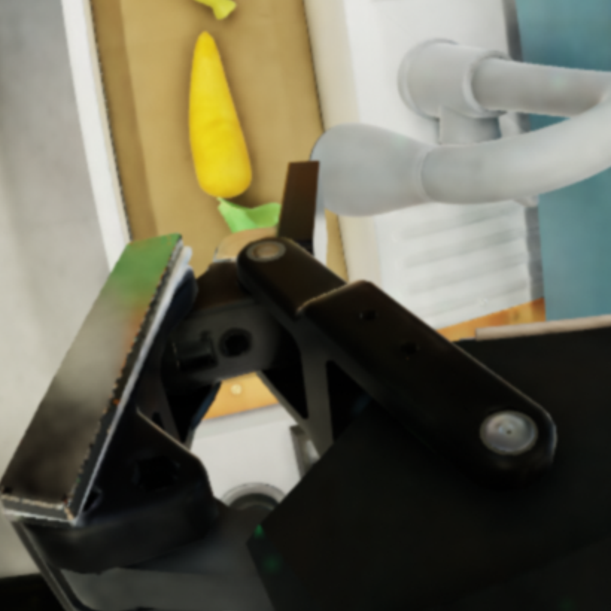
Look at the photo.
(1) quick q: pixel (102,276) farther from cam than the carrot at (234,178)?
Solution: Yes.
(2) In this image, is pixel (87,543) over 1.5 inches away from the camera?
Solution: Yes.
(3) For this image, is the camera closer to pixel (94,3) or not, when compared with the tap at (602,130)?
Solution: No.
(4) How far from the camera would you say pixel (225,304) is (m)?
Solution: Around 0.117 meters.
